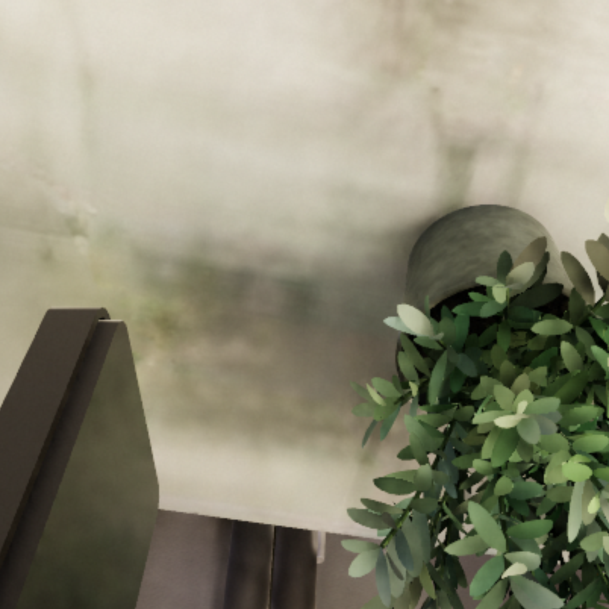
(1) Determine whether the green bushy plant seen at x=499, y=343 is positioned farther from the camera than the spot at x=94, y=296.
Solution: no
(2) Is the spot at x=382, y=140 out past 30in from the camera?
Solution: no
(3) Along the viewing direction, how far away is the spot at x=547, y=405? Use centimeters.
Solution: It's about 17.8cm away.
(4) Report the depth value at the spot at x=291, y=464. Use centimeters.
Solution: Estimated at 39.1cm.
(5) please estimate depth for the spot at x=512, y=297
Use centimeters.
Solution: 23.1cm.
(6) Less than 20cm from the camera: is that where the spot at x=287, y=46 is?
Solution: no
